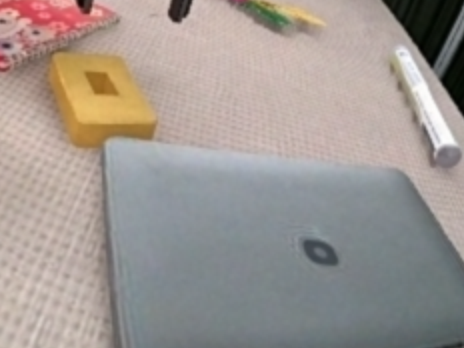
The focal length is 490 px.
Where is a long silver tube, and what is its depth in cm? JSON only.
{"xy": [445, 143], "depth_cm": 52.0}
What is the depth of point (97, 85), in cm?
46.7
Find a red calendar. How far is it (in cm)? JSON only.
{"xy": [29, 21], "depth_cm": 55.5}
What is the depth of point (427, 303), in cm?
31.9
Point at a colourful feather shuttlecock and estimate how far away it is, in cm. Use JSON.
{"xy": [263, 11], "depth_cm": 77.5}
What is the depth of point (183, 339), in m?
0.26
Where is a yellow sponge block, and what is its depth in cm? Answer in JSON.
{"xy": [113, 101], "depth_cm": 42.3}
